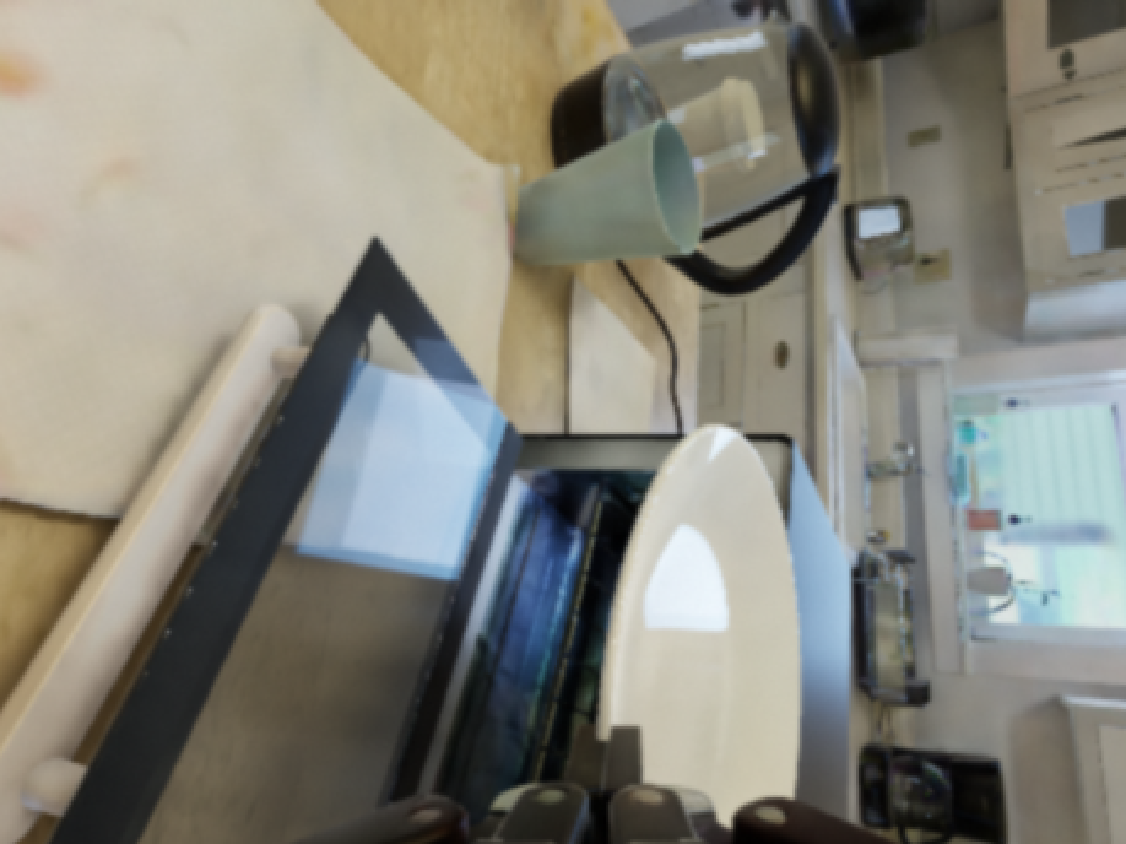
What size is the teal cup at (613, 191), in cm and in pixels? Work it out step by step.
Actual size ≈ 13.2 cm
Edge pixels: (518, 198), (698, 185)
Size in pixels = √((698 − 518)² + (198 − 185)²) = 180 px
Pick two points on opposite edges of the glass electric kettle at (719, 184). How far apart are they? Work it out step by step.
Actual size ≈ 21.0 cm
Edge pixels: (680, 37), (748, 292)
Size in pixels = √((748 − 680)² + (292 − 37)²) = 264 px
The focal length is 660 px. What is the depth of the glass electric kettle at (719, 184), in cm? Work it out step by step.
Distance = focal length × actual size ÷ size in pixels = 660 × 21.0 ÷ 264 = 52.5 cm
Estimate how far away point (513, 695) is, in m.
0.411
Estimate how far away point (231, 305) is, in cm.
29.5
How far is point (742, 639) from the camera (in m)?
0.265
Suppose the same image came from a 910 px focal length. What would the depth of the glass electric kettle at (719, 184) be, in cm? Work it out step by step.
Distance = focal length × actual size ÷ size in pixels = 910 × 21.0 ÷ 264 = 72.4 cm
